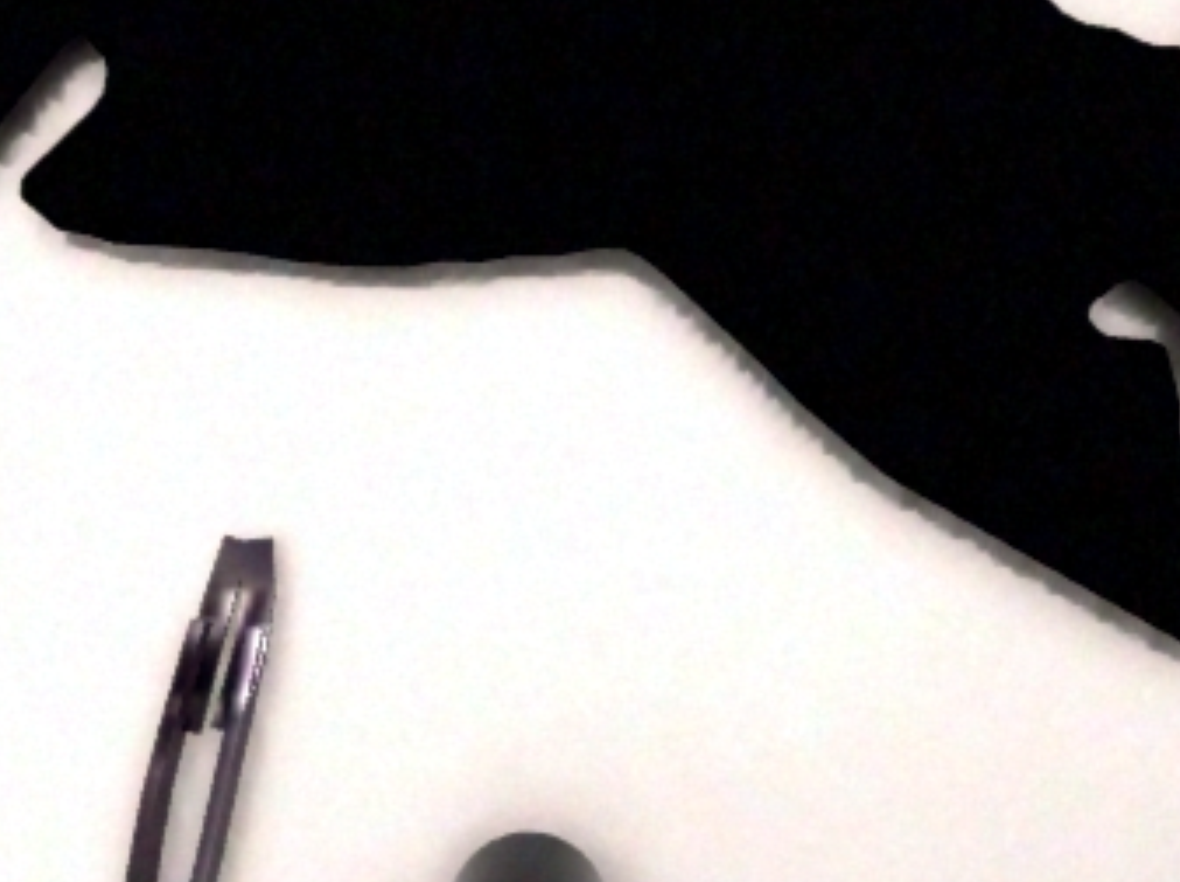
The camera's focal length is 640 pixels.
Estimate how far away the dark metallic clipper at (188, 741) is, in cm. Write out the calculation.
True size ≈ 2.3 cm
Edge pixels: (157, 735), (245, 754)
Size in pixels = √((245 − 157)² + (754 − 735)²) = 90 px
Depth = focal length × true size / size in pixels = 640 × 2.3 / 90 = 16.4 cm
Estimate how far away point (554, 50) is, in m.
0.195
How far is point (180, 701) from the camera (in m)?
0.175
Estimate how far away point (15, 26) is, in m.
0.204
